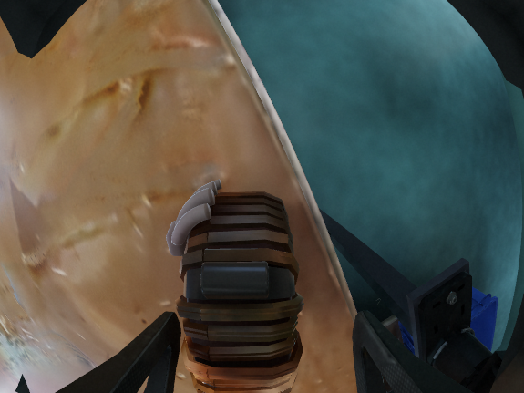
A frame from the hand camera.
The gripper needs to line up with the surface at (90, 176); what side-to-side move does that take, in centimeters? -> Should be 14.7 centimeters left.
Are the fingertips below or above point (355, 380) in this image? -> In the image, the fingertips are above point (355, 380).
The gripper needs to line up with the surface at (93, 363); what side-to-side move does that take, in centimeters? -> Should be 21.3 centimeters left.
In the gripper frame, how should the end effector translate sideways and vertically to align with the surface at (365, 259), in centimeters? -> It's 19.6 centimeters right and 20.8 centimeters down in the gripper's frame.
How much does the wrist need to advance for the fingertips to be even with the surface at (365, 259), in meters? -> Close to 0.294 meters.
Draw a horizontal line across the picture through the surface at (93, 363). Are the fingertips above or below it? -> The fingertips appear above the surface at (93, 363) in the picture.
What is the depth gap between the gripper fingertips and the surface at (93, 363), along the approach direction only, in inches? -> 1.4 inches more.
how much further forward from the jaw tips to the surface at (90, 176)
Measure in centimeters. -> The surface at (90, 176): 9.9 centimeters.
